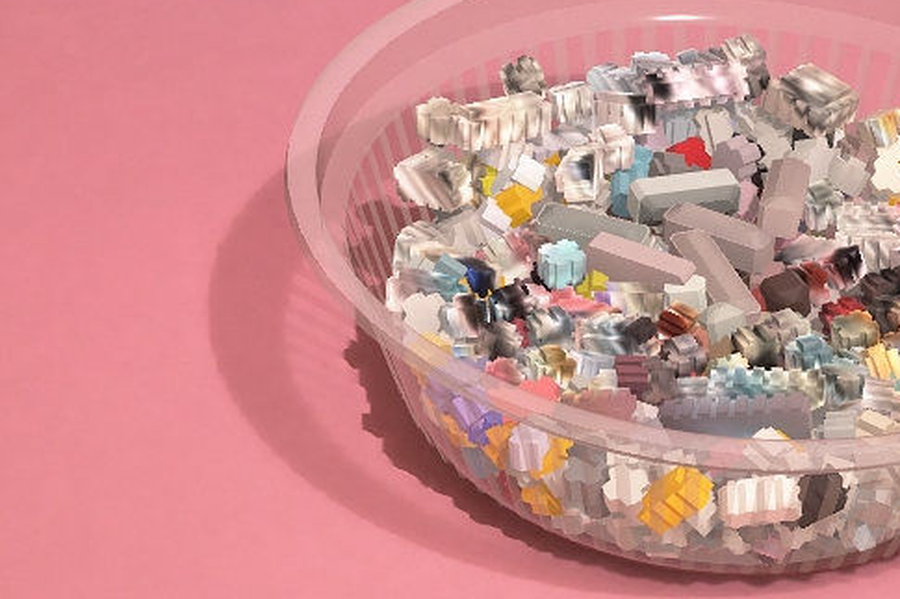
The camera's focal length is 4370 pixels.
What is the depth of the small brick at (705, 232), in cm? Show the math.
Physical span ≈ 2.1 cm
Endpoints: (662, 218), (773, 255)
Apparent span = √((773 - 662)² + (255 - 218)²) = 117 px
Depth = focal length × physical span / apparent span = 4370 × 2.1 / 117 = 78.4 cm
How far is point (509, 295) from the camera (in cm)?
76.5
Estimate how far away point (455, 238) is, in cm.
78.4
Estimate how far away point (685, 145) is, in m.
0.810
